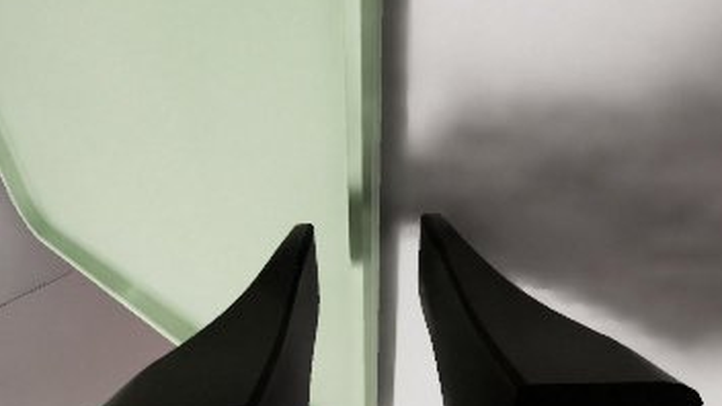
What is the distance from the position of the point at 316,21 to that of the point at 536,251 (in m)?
0.09

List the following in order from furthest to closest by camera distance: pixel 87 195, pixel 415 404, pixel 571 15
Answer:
pixel 87 195
pixel 415 404
pixel 571 15

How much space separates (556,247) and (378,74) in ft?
0.21

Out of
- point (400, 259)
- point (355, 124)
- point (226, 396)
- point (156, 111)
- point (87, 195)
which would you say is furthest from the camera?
point (87, 195)

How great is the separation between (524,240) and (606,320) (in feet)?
0.09

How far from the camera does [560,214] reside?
0.10 metres

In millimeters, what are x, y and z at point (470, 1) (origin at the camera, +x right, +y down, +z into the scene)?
(24, -45, 95)

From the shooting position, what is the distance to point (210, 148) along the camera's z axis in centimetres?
17.6

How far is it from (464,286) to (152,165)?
7.23 inches

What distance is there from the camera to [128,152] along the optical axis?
223mm

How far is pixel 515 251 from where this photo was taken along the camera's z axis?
114 millimetres

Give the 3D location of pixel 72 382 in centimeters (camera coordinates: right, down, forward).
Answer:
(-36.1, 22.5, 53.4)

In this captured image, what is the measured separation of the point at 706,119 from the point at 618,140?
0.047 ft

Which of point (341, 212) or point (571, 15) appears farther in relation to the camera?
point (341, 212)

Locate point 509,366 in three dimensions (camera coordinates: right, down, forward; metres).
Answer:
(0.019, 0.021, 0.055)

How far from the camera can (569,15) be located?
0.279ft

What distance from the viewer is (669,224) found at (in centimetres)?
9.0

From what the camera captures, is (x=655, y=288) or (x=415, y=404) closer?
(x=655, y=288)

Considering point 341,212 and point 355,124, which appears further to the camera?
point 341,212

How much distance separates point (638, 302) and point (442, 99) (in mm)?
67

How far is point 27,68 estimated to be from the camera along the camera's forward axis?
0.848 ft

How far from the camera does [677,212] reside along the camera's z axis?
88 millimetres

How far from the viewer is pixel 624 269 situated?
99 millimetres
